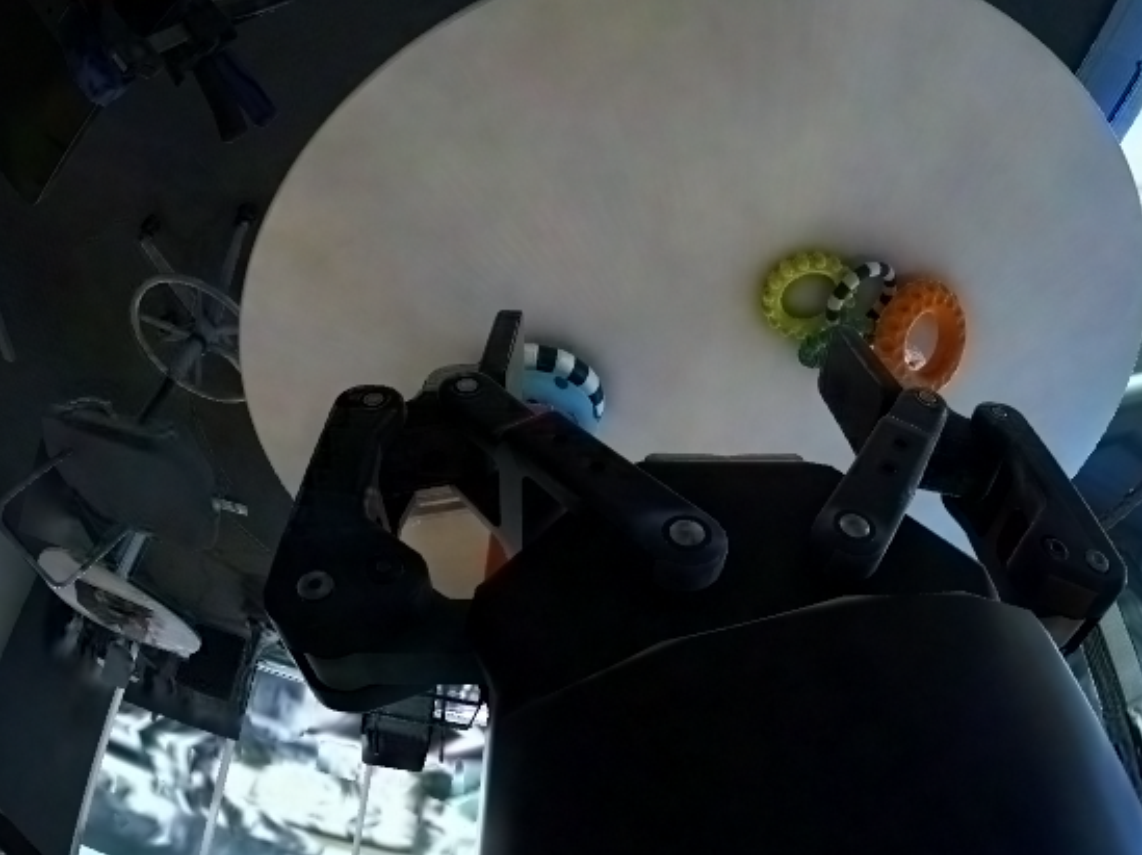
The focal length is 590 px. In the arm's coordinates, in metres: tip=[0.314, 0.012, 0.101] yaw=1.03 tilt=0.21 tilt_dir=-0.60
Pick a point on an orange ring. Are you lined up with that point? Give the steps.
Orange ring: pixel (916, 306)
Spot straight below the gripper: (641, 118)
Error right in the image ≈ 0.195 m
Error up in the image ≈ -0.098 m
Image right, in the arm's axes = (cos(yaw), sin(yaw)) = (cos(1.03), sin(1.03)) = (0.515, 0.857)
Image up, in the arm's axes = (-sin(yaw), cos(yaw)) = (-0.857, 0.515)
Move = error right × image right + error up × image up = 0.195 × (0.515, 0.857) + (-0.098) × (-0.857, 0.515) = (0.184, 0.117) m
New position = tip + move = (0.314, 0.012) + (0.184, 0.117) = (0.498, 0.129) m
Distance to move = √(0.184² + 0.117²) = 0.218 m
Lined up (within 0.02 m)? 0.218 ≥ 0.02, so no
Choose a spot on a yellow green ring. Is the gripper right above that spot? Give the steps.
Yellow green ring: pixel (803, 263)
Spot straight below the gripper: (641, 118)
Error right in the image ≈ 0.111 m
Error up in the image ≈ -0.082 m
Image right, in the arm's axes = (cos(yaw), sin(yaw)) = (cos(1.03), sin(1.03)) = (0.515, 0.857)
Image up, in the arm's axes = (-sin(yaw), cos(yaw)) = (-0.857, 0.515)
Move = error right × image right + error up × image up = 0.111 × (0.515, 0.857) + (-0.082) × (-0.857, 0.515) = (0.127, 0.053) m
New position = tip + move = (0.314, 0.012) + (0.127, 0.053) = (0.441, 0.065) m
Distance to move = √(0.127² + 0.053²) = 0.138 m
Lined up (within 0.02 m)? 0.138 ≥ 0.02, so no
